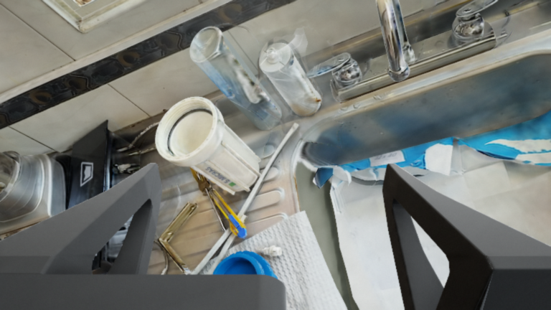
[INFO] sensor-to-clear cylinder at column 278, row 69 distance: 0.669 m
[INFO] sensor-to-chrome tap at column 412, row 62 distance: 0.728 m
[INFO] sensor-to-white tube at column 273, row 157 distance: 0.787 m
